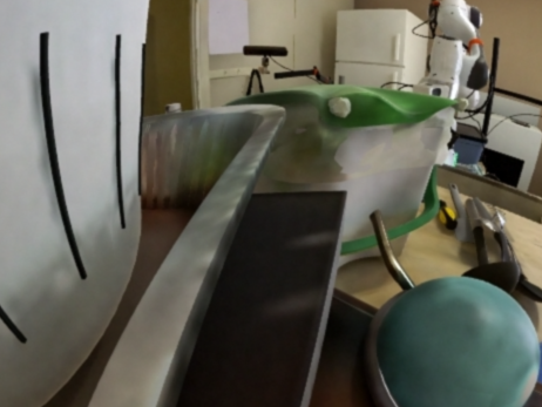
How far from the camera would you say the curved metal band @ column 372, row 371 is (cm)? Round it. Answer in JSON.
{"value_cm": 8}

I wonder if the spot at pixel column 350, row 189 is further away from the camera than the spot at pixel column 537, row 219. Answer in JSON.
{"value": false}

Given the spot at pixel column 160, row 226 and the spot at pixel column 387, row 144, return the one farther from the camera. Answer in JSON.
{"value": "spot at pixel column 387, row 144"}

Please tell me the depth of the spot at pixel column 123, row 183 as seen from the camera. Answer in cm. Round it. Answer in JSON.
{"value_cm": 8}

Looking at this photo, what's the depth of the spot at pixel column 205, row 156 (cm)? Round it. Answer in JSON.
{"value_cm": 20}

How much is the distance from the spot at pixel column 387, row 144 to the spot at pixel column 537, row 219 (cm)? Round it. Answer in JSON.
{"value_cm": 86}

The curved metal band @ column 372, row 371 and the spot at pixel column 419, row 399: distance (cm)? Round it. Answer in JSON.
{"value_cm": 2}

